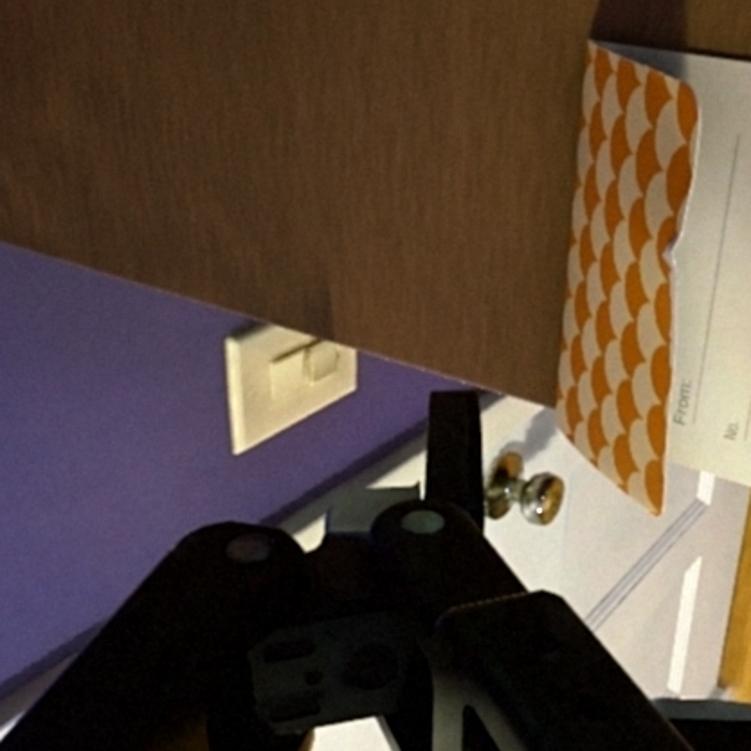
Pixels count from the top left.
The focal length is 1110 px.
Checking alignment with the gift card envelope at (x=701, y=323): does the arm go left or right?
Easy: right.
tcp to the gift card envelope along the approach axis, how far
Close to 8.3 cm.
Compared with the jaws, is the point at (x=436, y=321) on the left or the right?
Confirmed: left.
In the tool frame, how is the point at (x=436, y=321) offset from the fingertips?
It's 3.6 cm to the left, 2.2 cm down and 12.5 cm forward in the gripper's frame.
